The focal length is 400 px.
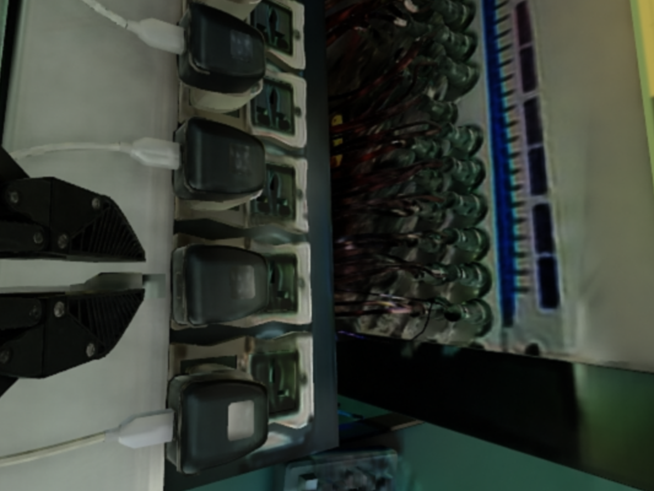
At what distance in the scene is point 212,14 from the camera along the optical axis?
0.722ft

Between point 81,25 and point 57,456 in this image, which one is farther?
point 81,25

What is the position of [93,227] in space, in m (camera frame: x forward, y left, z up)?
(0.137, 0.087, 0.007)

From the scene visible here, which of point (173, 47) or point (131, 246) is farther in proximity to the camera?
point (173, 47)

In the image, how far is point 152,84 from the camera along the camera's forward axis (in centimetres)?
25.0

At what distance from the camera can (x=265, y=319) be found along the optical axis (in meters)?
0.284

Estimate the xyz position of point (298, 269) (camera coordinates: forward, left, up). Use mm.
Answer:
(308, 24, -18)

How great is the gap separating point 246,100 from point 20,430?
0.233m

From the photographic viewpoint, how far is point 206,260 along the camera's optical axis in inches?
7.97

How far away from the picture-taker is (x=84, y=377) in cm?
20.8

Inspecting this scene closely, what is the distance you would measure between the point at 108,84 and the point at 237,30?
0.088 m

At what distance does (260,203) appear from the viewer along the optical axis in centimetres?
29.2

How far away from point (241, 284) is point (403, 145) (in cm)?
25.7

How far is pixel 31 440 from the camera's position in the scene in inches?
7.47

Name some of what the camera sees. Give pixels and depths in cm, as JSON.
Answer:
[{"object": "black power adapter", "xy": [241, 63], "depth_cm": 23.0}, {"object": "white usb cable", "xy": [23, 456], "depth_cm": 15.3}, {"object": "usb plug", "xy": [149, 27], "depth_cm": 20.2}]

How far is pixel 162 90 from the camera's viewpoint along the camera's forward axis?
0.254 metres

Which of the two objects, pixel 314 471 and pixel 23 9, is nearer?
pixel 23 9

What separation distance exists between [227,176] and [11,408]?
162 mm
